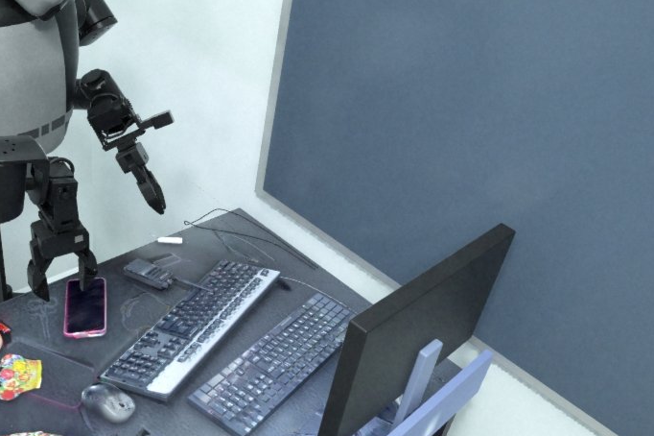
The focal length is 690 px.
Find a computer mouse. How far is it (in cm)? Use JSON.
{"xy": [106, 400], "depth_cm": 126.3}
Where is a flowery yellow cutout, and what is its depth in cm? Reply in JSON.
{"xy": [12, 375], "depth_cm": 130.0}
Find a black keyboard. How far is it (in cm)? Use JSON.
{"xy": [233, 395], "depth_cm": 134.1}
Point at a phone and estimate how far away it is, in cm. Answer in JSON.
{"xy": [79, 302], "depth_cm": 147.1}
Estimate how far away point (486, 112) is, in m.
1.29
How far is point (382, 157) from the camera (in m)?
1.49
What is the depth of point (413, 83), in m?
1.38
